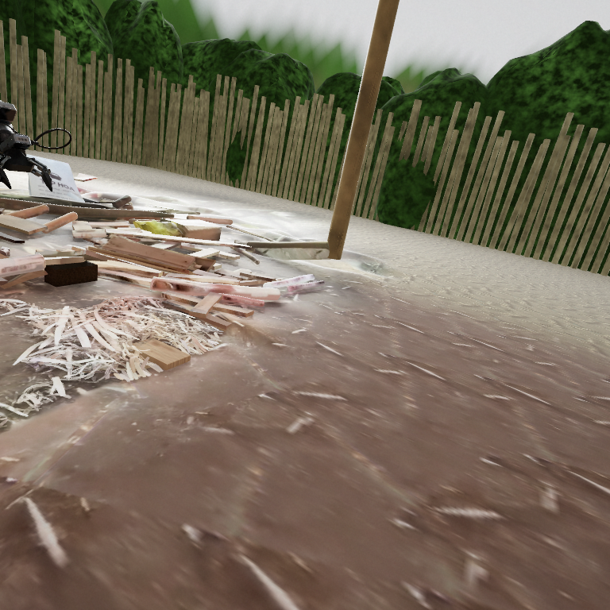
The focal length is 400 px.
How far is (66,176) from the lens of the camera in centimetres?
214.3

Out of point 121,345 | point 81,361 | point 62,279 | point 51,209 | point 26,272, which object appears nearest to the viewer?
point 81,361

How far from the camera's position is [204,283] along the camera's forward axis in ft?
3.970

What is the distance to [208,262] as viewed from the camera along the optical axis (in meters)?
1.459

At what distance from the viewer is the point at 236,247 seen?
1857 millimetres

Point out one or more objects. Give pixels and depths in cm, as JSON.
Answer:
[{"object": "light brown wood block", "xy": [158, 348], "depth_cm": 82.8}]

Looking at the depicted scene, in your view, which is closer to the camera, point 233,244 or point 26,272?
point 26,272

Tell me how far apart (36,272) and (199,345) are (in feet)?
1.638

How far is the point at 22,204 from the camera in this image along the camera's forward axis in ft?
5.821

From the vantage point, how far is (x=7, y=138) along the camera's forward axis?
1083 millimetres

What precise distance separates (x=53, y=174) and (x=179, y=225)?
783 millimetres

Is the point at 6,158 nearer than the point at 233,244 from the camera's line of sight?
Yes

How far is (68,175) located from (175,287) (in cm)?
149.6

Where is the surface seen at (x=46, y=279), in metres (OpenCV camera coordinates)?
(-0.700, -0.068, 1.080)

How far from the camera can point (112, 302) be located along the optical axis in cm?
101.6

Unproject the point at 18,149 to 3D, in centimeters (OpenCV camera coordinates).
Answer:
(-80.1, -43.5, 111.6)

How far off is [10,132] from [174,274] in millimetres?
586

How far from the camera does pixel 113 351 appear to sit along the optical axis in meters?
0.786
